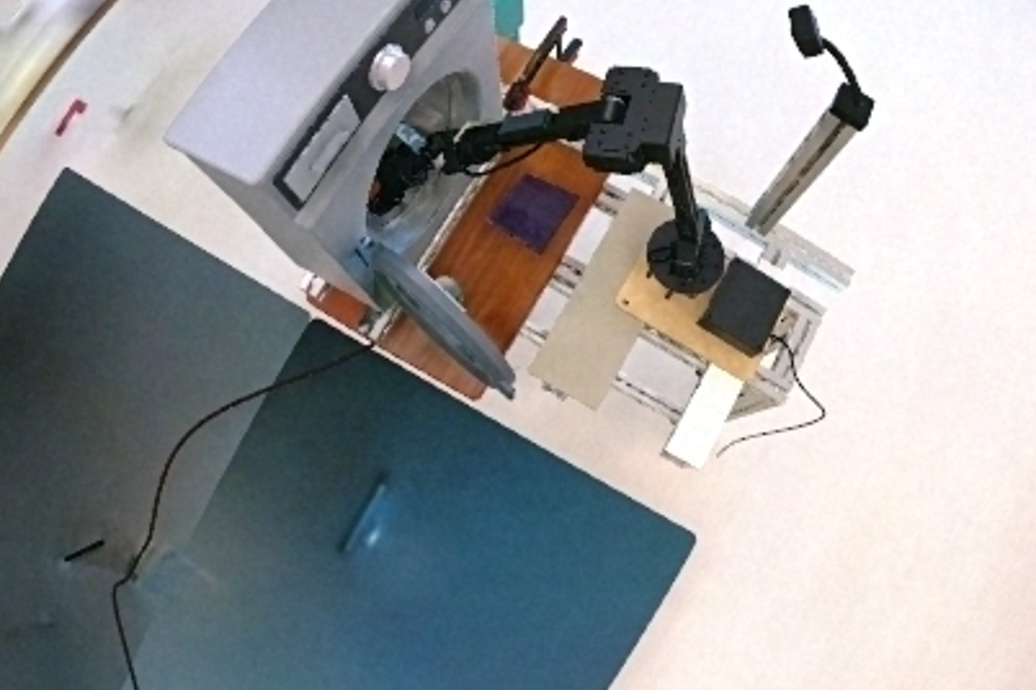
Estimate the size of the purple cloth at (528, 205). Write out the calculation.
Actual span ≈ 10.2 cm
Opposite edges: (507, 190), (559, 226)
Span in pixels = √((559 - 507)² + (226 - 190)²) = 63 px
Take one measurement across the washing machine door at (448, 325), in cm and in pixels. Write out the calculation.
Actual span ≈ 22.8 cm
Opposite edges: (371, 250), (515, 390)
Span in pixels = √((515 - 371)² + (390 - 250)²) = 201 px
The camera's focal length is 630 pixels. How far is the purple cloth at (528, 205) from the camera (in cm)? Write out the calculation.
Depth = focal length × actual span / span in pixels = 630 × 10.2 / 63 = 102.0 cm
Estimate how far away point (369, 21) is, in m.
0.509
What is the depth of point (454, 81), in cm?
75.0
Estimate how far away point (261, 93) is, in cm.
50.3
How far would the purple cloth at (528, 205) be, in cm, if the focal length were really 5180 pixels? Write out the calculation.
Depth = focal length × actual span / span in pixels = 5180 × 10.2 / 63 = 838.7 cm
